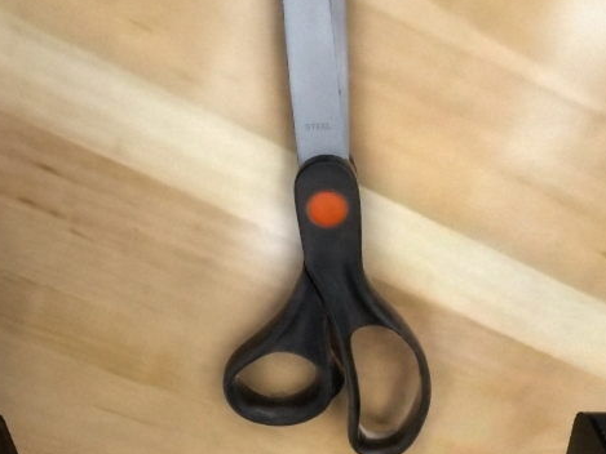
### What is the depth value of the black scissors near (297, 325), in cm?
roughly 17 centimeters

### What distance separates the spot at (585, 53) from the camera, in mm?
roughly 137 millimeters

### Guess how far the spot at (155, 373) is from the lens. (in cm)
roughly 20 centimeters

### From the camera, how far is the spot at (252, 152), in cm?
roughly 16 centimeters

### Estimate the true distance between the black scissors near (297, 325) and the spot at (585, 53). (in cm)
roughly 11 centimeters

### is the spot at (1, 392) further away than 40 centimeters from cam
no

